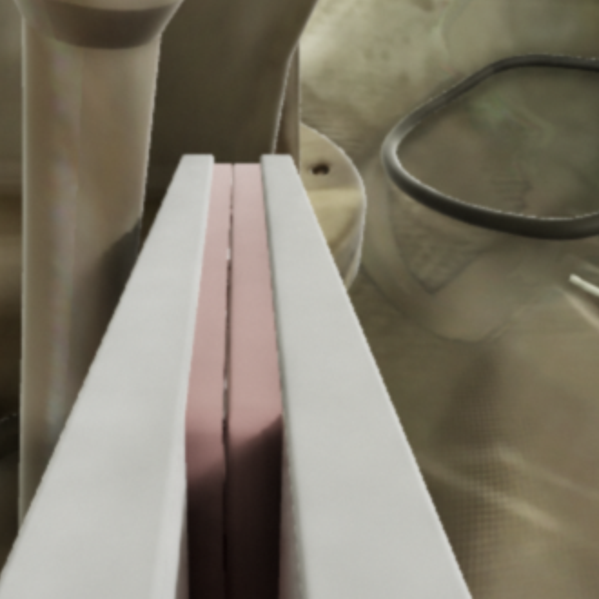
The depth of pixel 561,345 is 0.276 m.
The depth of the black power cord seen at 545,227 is 0.220 m.
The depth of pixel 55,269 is 0.075 m.
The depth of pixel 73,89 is 0.064 m.
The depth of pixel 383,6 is 0.403 m.
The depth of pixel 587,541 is 0.215 m.
